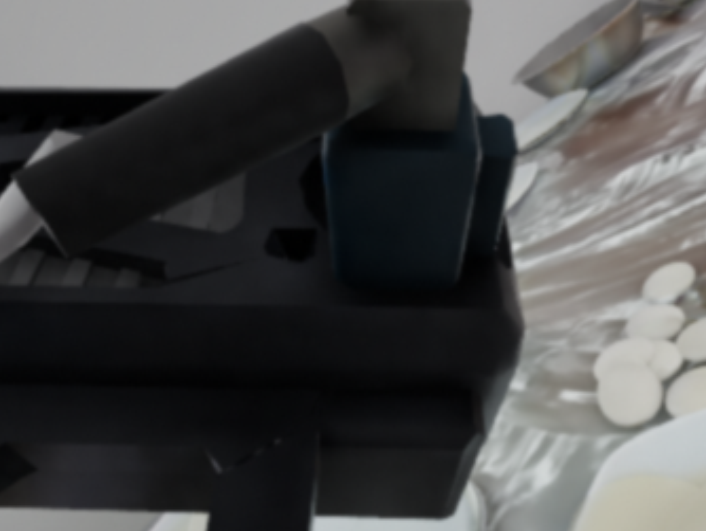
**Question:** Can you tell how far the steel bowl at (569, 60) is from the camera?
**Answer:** 101.7 cm

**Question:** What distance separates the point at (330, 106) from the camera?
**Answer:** 3.0 cm

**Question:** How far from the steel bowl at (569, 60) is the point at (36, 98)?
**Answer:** 110.0 cm

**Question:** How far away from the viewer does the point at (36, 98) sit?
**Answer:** 6.3 cm

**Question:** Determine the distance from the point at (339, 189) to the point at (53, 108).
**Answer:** 4.2 cm

